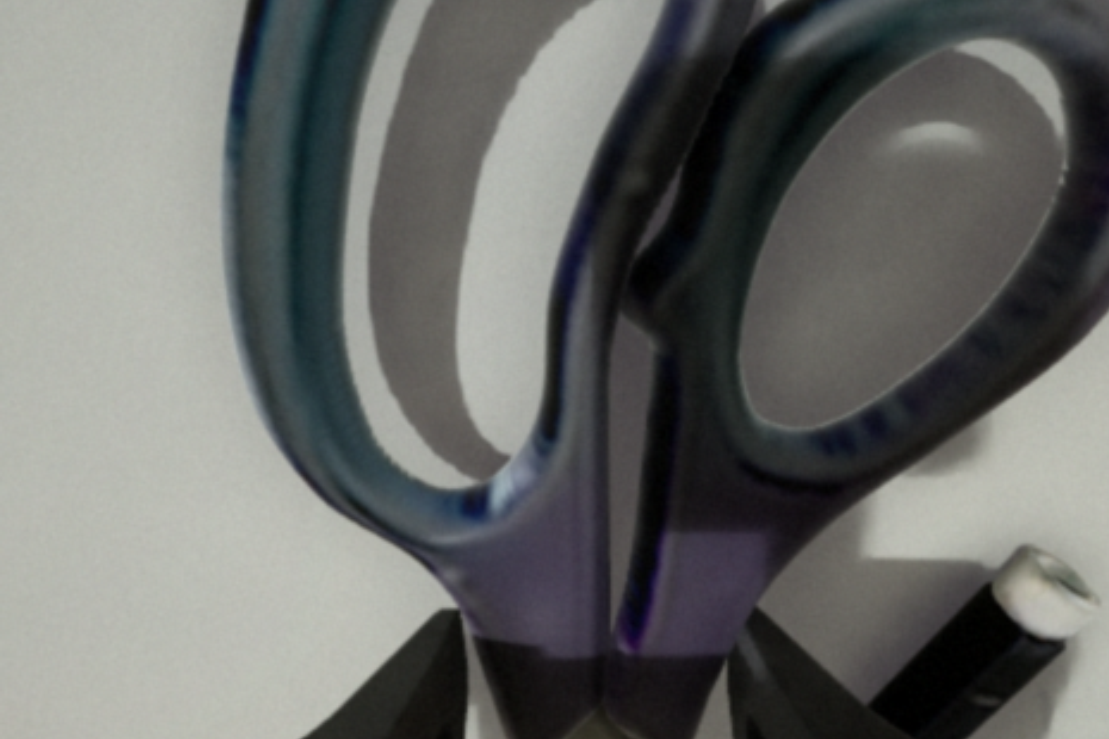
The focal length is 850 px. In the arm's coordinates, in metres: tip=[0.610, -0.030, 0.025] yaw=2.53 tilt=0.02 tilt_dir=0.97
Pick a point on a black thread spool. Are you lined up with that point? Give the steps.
Black thread spool: pixel (1024, 632)
Where the gripper would land: (595, 538)
Offset right in the picture: about 0.067 m
Offset up in the picture: about -0.009 m
Picture right, in the arm's axes = (cos(yaw), sin(yaw)) = (cos(2.53), sin(2.53)) = (-0.819, 0.574)
Picture up, in the arm's axes = (-sin(yaw), cos(yaw)) = (-0.574, -0.819)
Move = offset right * picture right + offset up * picture up = 0.067 * (-0.819, 0.574) + (-0.009) * (-0.574, -0.819) = (-0.050, 0.046) m
Goal = tip + move = (0.610, -0.030) + (-0.050, 0.046) = (0.560, 0.016) m
Length of the move = sqrt((-0.050)^2 + 0.046^2) = 0.068 m
Lined up (within 0.02 m)? 0.068 >= 0.02, so no
